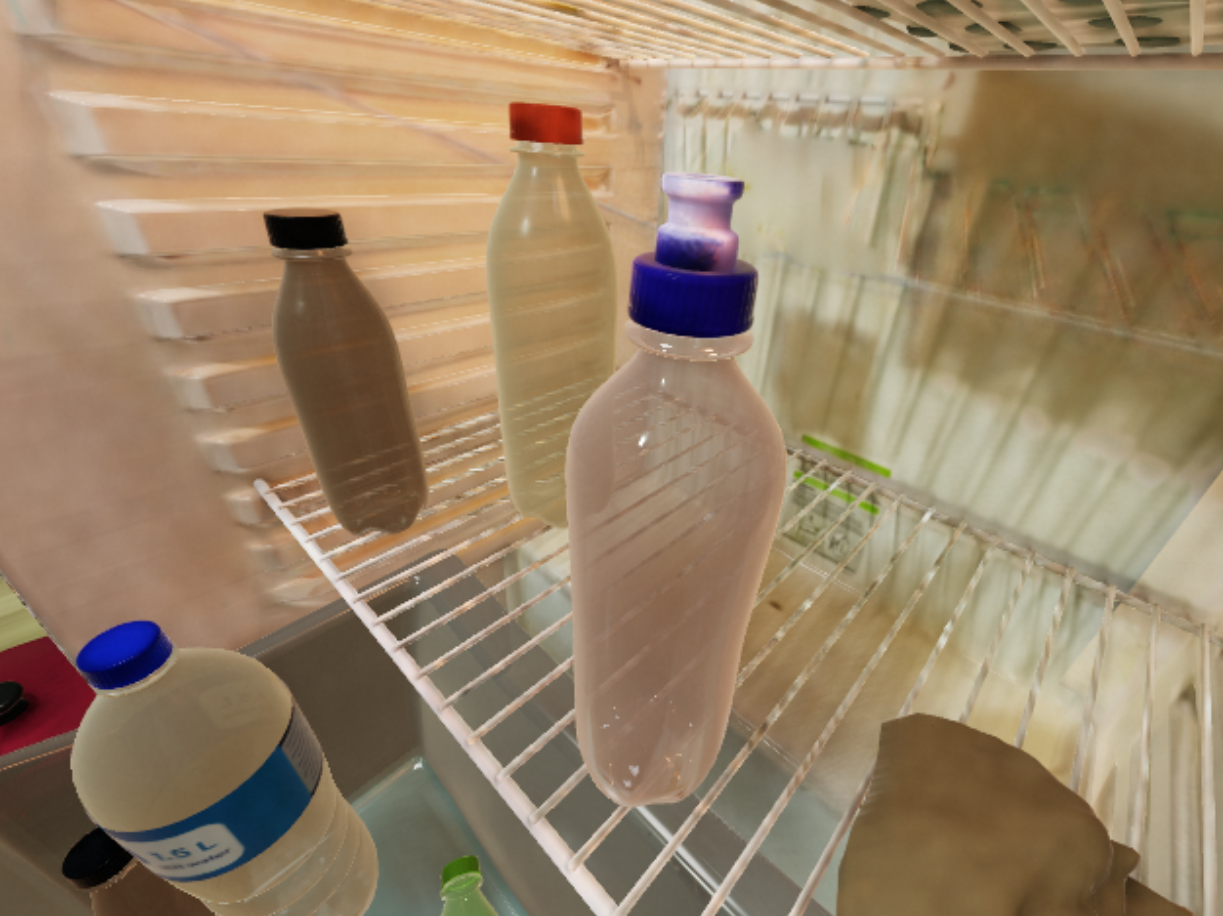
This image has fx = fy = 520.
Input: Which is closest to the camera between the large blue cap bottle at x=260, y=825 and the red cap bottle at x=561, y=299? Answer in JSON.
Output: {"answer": "red cap bottle"}
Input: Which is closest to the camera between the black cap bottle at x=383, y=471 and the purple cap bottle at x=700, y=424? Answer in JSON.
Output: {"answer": "purple cap bottle"}
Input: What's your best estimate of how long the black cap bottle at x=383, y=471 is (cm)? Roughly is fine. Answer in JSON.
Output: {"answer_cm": 15}
